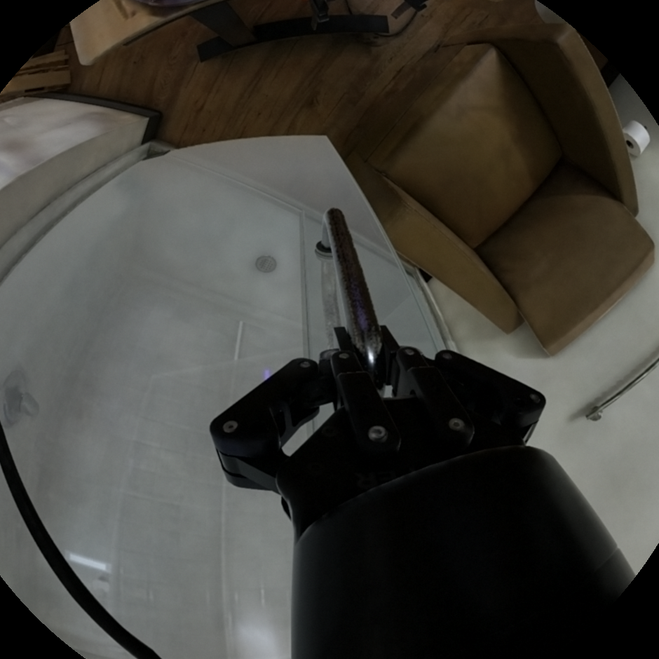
Prompt: Determine whether point (521, 514) is located at a distance greater than 10 mm from the camera.
Response: yes

Prompt: Let me know the depth of the brown armchair at (494, 132).
Response: 548 mm

Prompt: depth from camera for point (371, 407)
Response: 84 mm

